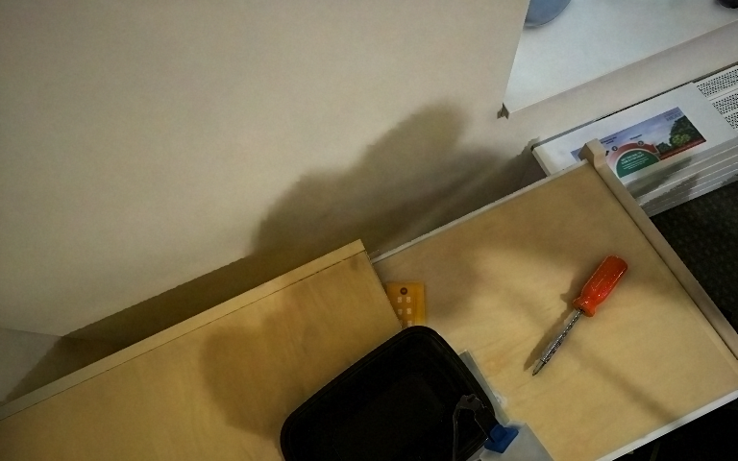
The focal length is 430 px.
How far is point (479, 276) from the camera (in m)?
0.599
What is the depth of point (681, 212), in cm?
129.3
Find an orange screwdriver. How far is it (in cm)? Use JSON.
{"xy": [604, 279], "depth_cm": 55.0}
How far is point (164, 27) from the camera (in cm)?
31.9
